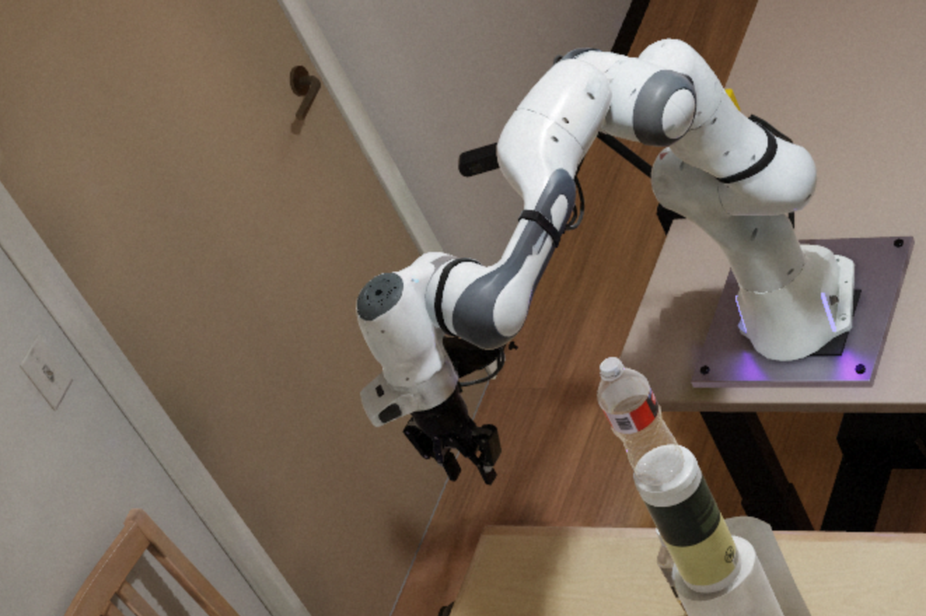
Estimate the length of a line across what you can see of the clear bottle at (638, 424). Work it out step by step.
Actual size ~ 6.2 cm
Endpoints: (616, 436), (660, 414)
Apparent size = sqrt((660 - 616)**2 + (436 - 414)**2) = 49 px
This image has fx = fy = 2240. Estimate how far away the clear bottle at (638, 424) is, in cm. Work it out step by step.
Depth = focal length * actual size / apparent size = 2240 * 6.2 / 49 = 283.4 cm
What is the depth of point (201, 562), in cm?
411.5
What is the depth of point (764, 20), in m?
4.165
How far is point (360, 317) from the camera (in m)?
2.863
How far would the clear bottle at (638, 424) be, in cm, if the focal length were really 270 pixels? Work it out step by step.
Depth = focal length * actual size / apparent size = 270 * 6.2 / 49 = 34.2 cm
